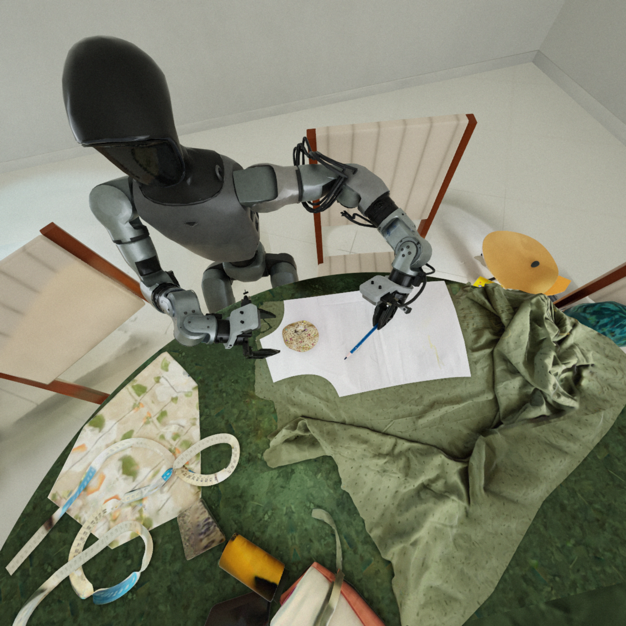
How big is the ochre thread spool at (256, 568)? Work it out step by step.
Actual size: about 12.0 cm
Opposite edges: (223, 547), (284, 587)
Size in the image = sqrt((284 - 223)^2 + (587 - 547)^2) = 73 px
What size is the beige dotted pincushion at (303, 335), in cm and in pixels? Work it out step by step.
Actual size: about 8.6 cm
Opposite edges: (284, 341), (318, 331)
Size in the image = sqrt((318 - 284)^2 + (341 - 331)^2) = 35 px
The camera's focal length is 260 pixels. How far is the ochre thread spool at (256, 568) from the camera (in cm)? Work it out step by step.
Distance = focal length * actual size / size in the image = 260 * 12.0 / 73 = 42.7 cm
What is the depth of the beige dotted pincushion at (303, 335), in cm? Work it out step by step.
Distance = focal length * actual size / size in the image = 260 * 8.6 / 35 = 63.9 cm
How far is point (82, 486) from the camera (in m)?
0.537
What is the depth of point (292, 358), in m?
0.617
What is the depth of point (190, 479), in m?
0.528
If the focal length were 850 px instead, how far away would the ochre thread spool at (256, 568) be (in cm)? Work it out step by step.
Distance = focal length * actual size / size in the image = 850 * 12.0 / 73 = 139.7 cm
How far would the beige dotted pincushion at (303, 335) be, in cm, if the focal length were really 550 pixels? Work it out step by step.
Distance = focal length * actual size / size in the image = 550 * 8.6 / 35 = 135.1 cm
